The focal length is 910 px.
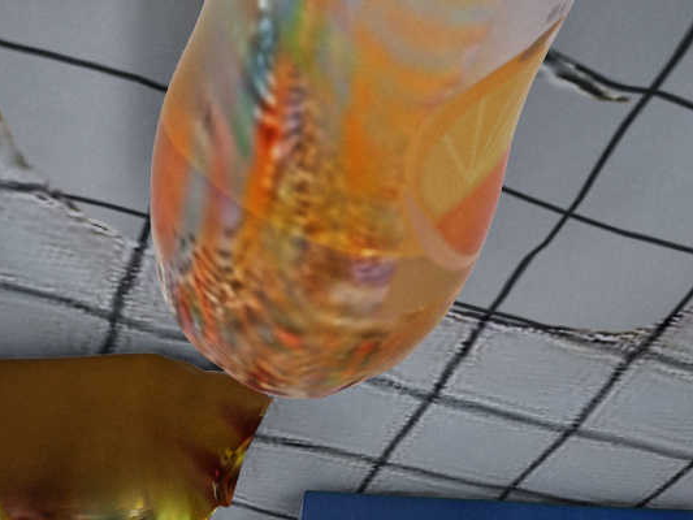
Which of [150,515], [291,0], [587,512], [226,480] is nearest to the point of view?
[291,0]

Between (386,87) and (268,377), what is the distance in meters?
0.067

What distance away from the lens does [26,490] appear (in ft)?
0.705

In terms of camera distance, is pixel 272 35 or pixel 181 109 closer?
pixel 272 35

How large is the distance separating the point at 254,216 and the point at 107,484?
0.099m

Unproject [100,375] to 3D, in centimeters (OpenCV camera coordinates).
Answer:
(-6.7, 3.1, 24.6)

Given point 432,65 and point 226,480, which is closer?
point 432,65

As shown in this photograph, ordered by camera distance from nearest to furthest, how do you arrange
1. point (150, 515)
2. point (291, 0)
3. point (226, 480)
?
point (291, 0)
point (150, 515)
point (226, 480)

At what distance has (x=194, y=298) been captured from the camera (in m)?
0.168

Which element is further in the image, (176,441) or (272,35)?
(176,441)

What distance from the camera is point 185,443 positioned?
234 mm

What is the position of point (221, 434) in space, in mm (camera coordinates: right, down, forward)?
(-33, 47, 243)

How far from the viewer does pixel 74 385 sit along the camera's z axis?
0.799ft

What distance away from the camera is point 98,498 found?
214 millimetres

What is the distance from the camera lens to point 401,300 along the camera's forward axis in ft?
0.525

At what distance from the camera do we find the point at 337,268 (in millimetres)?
152

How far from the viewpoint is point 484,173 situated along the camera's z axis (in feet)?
0.499

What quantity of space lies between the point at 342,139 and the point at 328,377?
2.12 inches

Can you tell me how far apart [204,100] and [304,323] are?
1.66 inches

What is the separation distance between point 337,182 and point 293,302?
2.5cm

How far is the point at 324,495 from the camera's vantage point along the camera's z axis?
30.2cm

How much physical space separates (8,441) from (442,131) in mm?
149

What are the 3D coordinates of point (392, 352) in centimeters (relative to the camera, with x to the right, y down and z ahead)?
(0.9, 1.8, 17.3)
